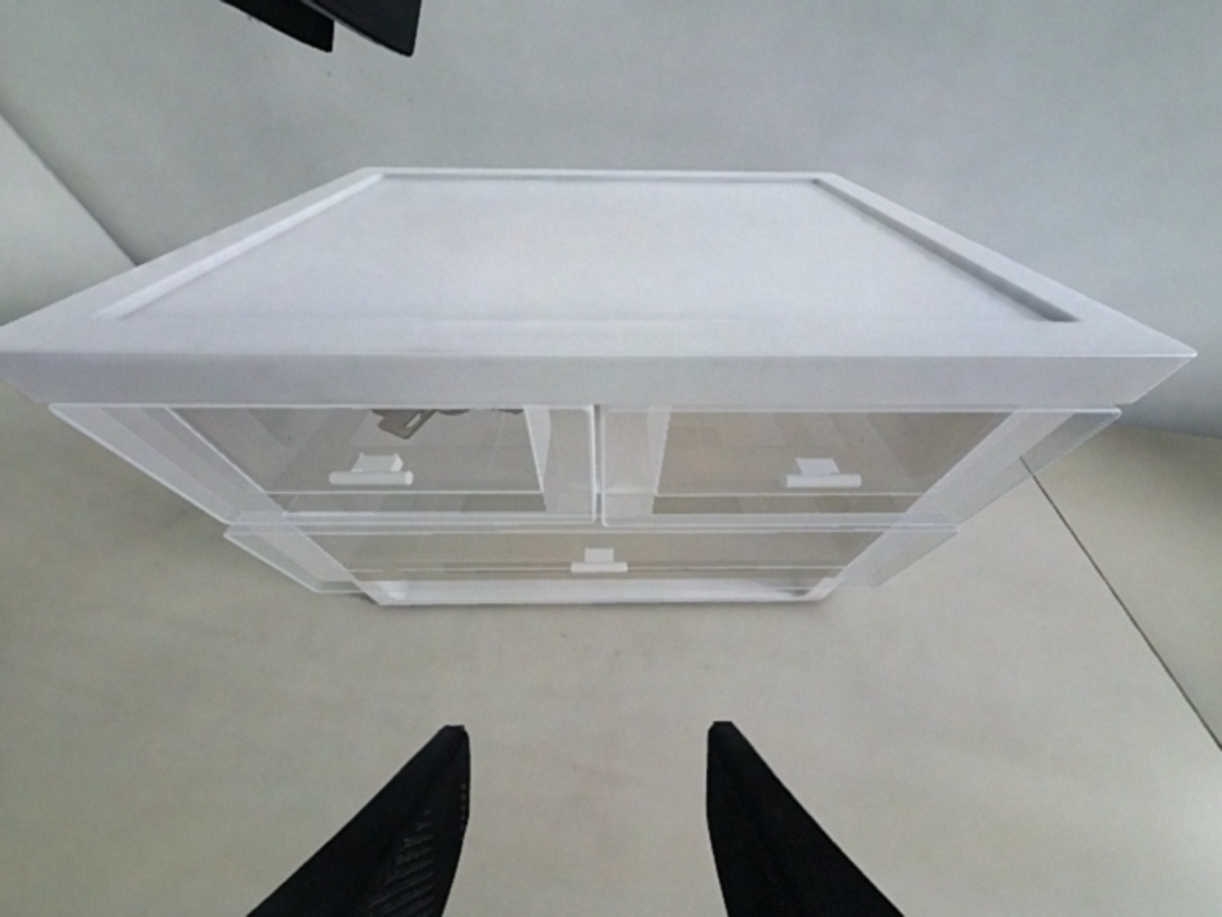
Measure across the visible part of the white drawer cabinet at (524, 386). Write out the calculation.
Physical size ≈ 34.3 cm
Endpoints: (9, 386), (1154, 386)
Size in pixels = 1154 − 9 = 1145 px
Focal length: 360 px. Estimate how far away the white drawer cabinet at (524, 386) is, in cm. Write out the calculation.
Depth = focal length × physical size ÷ size in pixels = 360 × 34.3 ÷ 1145 = 10.8 cm
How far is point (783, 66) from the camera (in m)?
0.304
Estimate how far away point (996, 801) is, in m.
0.212
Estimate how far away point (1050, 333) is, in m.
0.110
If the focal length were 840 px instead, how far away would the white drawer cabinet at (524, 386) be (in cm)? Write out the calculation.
Depth = focal length × physical size ÷ size in pixels = 840 × 34.3 ÷ 1145 = 25.2 cm
